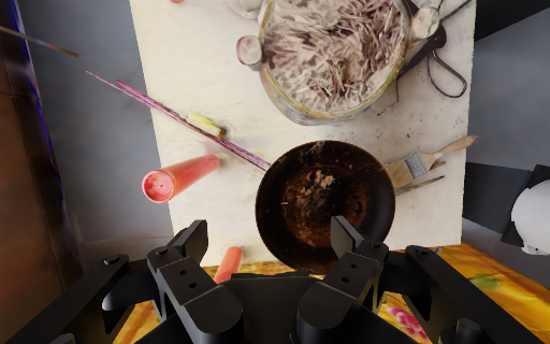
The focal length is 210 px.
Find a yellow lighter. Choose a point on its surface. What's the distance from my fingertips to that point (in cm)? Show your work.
Where the fingertips would meet: pixel (269, 227), depth ~ 15.0 cm
Yellow lighter: pixel (215, 130), depth ~ 39.4 cm
Forward = object depth - fingertip depth = 39.4 - 15.0 = 24.4 cm
Right of the fingertips ~ -10.9 cm
Down from the fingertips ~ -11.8 cm
Straight-line distance = sqrt(forward**2 + right**2 + down**2) = sqrt(24.4**2 + (-10.9)**2 + (-11.8)**2) = 29.2 cm
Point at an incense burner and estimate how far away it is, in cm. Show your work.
Pixel: (295, 51)
Edge pixels: (240, 63), (403, 63)
Size in pixels = 403 - 240 = 163 px
Physical size ~ 18.8 cm
Depth = focal length * physical size / size in pixels = 210 * 18.8 / 163 = 24.2 cm
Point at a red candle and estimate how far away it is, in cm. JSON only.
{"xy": [197, 168], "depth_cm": 30.1}
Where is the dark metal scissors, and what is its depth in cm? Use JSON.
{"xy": [435, 42], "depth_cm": 36.7}
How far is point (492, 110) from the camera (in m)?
0.887
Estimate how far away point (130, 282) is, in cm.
8.9
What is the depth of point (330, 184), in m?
0.295
